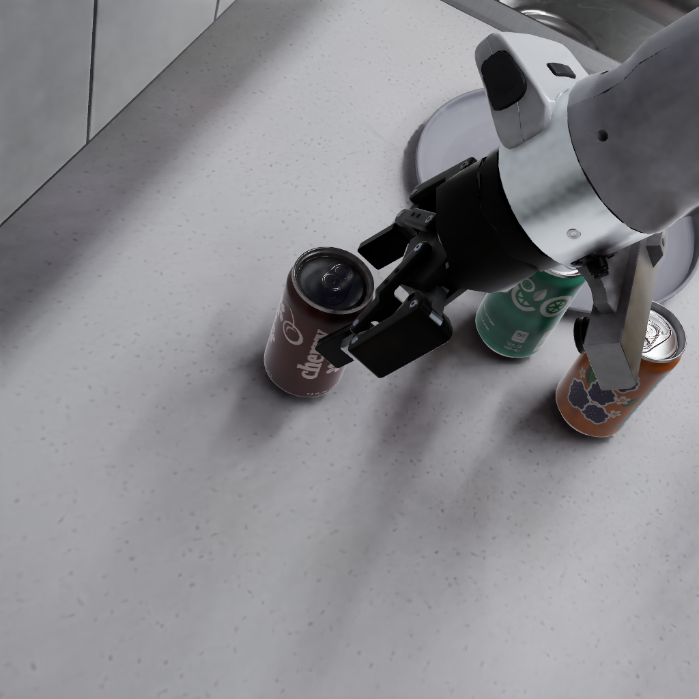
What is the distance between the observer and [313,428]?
0.728m

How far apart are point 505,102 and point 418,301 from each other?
114mm

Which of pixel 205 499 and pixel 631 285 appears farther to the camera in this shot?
pixel 205 499

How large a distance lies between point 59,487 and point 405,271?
255 mm

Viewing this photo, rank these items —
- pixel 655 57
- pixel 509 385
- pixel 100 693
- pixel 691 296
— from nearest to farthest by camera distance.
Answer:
pixel 655 57 → pixel 100 693 → pixel 509 385 → pixel 691 296

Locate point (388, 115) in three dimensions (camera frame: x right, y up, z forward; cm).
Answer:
(3.4, 20.9, 94.0)

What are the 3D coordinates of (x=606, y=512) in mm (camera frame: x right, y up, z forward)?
(182, -116, 746)

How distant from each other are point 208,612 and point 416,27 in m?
0.633

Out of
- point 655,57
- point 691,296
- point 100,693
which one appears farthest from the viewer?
point 691,296

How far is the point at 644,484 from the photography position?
76.8 cm

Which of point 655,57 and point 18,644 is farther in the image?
point 18,644

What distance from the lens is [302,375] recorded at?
710 mm

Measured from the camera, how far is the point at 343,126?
0.917 metres

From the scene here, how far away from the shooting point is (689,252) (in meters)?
0.917

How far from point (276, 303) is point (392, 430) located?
132mm

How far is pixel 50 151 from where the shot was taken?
2.545 feet

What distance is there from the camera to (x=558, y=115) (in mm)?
522

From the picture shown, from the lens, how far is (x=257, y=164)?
86.5 cm

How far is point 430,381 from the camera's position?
0.777m

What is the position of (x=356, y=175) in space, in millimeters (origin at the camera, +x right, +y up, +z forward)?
(6, 147, 886)

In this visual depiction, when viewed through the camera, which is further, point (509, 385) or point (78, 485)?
point (509, 385)

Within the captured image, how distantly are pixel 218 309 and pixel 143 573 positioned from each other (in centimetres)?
21.2

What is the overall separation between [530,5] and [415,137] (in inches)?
19.63
